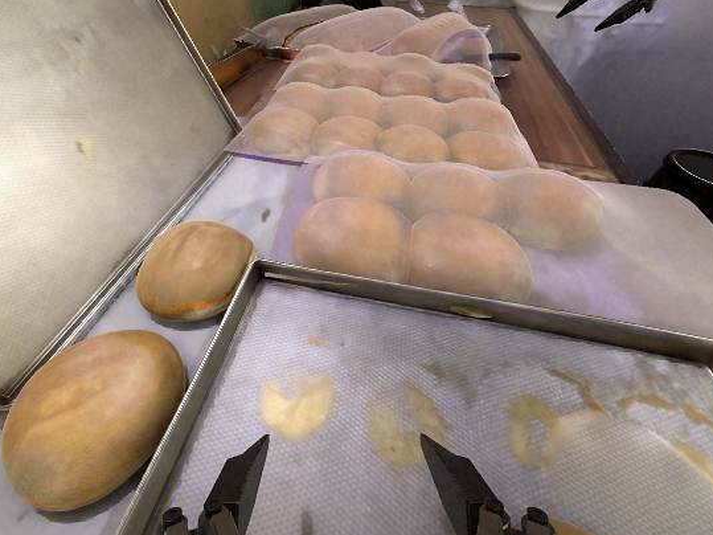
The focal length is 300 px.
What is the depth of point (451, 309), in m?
0.31
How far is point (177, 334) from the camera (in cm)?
29.2
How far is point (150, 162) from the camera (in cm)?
37.9
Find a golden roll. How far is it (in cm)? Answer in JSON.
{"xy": [184, 280], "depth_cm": 27.9}
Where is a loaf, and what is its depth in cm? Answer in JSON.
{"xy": [290, 23], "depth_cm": 80.2}
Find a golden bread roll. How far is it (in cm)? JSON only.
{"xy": [94, 424], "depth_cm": 20.2}
